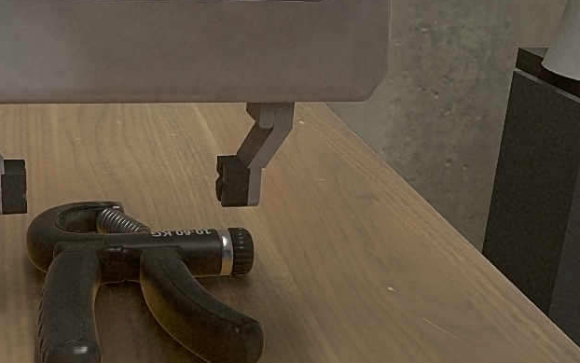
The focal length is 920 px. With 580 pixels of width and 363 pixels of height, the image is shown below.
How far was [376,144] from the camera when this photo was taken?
1.46 meters

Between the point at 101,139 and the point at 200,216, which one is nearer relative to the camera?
the point at 200,216

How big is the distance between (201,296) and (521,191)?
2.026ft

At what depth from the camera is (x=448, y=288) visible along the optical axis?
1.437ft

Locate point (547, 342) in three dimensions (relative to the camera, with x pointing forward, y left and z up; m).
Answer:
(0.396, -0.109, -0.069)

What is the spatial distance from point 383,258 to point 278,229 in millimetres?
61

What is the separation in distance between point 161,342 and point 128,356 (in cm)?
1.8

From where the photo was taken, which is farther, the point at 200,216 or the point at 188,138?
the point at 188,138

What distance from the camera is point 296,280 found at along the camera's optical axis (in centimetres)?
43.2

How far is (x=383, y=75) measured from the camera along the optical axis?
361 millimetres

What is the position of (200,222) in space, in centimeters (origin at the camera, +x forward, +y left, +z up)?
(49.0, 4.8, -2.2)

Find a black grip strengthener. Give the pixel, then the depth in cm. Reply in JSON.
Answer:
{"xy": [71, 255], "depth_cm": 38.8}

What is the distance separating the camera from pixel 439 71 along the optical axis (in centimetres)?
144.6

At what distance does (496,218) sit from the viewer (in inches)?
38.07

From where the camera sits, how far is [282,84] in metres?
0.35

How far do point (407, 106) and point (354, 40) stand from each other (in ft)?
3.65

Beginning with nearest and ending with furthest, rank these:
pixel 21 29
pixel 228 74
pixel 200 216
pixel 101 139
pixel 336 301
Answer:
pixel 21 29
pixel 228 74
pixel 336 301
pixel 200 216
pixel 101 139

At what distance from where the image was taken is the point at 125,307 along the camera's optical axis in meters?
0.39
